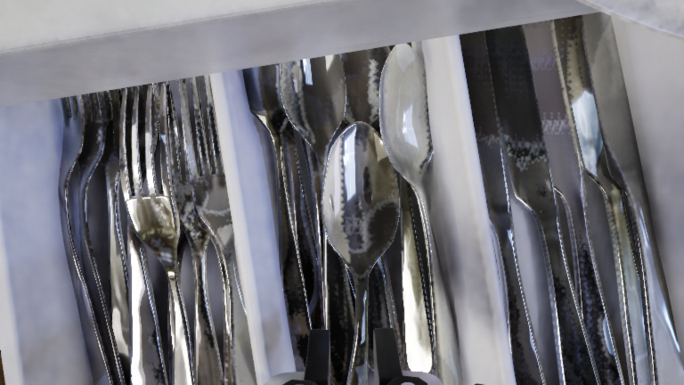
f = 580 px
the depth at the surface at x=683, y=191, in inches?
9.6 inches
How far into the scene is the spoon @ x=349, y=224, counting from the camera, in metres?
0.253 metres
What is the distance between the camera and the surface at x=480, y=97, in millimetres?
270 millimetres
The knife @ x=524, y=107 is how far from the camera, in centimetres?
26.9 centimetres
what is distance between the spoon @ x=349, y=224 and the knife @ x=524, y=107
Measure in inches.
3.9 inches
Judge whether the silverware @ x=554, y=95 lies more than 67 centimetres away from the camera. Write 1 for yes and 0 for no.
0
